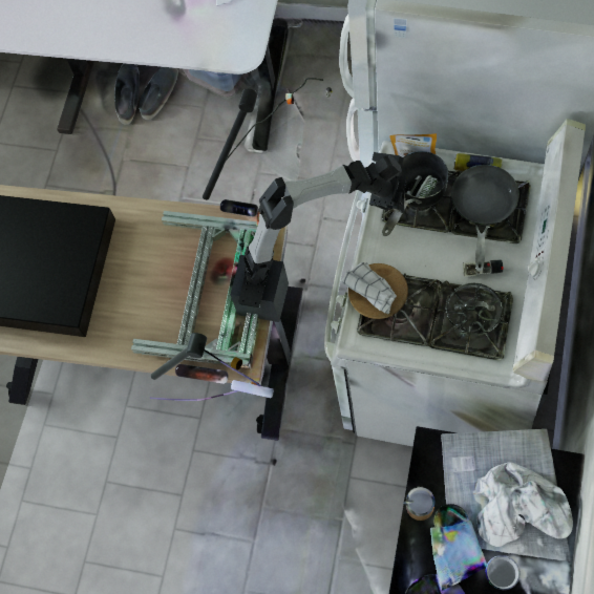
Is it the glass pot lid at (470, 314) or the point at (321, 508) that's closer to the camera?
the glass pot lid at (470, 314)

What distance is the grey woven placemat at (469, 447) from the camera at (m)?
3.11 metres

Which one is more in the foreground, the point at (87, 274) or the point at (330, 422)?
the point at (87, 274)

Which has the larger depth value, the white oven handle at (341, 259) or the point at (329, 435)?
the point at (329, 435)

What depth does the camera see the point at (231, 266) at (m)?
3.44 metres

Checking: how far is the point at (87, 206) from my camera right now (m)?
3.47 metres

The point at (412, 12) is how far from the camera (m)?
2.81 metres

